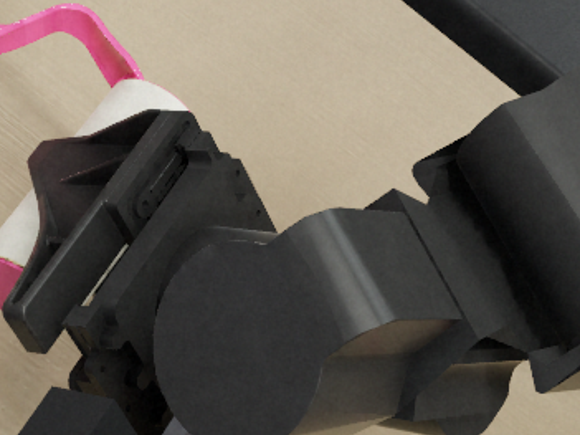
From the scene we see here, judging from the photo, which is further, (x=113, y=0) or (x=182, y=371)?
(x=113, y=0)

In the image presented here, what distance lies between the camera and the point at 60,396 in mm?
470

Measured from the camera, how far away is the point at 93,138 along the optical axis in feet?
1.941

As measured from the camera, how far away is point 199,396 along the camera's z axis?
430mm

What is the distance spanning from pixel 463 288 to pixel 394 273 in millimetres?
31

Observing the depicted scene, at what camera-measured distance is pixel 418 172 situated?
0.481 m

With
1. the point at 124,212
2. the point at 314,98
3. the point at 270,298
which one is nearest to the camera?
the point at 270,298

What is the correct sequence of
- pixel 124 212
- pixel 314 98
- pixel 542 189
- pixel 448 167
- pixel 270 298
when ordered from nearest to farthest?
pixel 270 298, pixel 542 189, pixel 448 167, pixel 124 212, pixel 314 98

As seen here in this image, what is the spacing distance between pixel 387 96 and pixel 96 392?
37.2 centimetres

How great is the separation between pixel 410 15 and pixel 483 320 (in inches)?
18.07

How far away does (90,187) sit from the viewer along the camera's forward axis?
0.573 m

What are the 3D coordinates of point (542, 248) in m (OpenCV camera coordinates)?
(0.070, 0.009, 0.447)

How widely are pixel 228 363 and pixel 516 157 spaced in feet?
0.330

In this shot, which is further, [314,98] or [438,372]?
[314,98]

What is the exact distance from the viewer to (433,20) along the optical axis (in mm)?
1174

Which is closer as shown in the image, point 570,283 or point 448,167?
point 570,283

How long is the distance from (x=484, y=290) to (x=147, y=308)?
0.399ft

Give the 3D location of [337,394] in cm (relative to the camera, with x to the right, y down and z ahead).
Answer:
(1.3, 4.7, 41.9)

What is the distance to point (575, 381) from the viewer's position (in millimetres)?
460

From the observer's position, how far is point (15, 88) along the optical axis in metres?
0.816

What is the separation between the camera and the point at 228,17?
85.8cm

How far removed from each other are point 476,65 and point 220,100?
0.144 metres

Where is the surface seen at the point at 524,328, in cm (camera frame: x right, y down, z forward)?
(6.8, 3.2, 46.5)
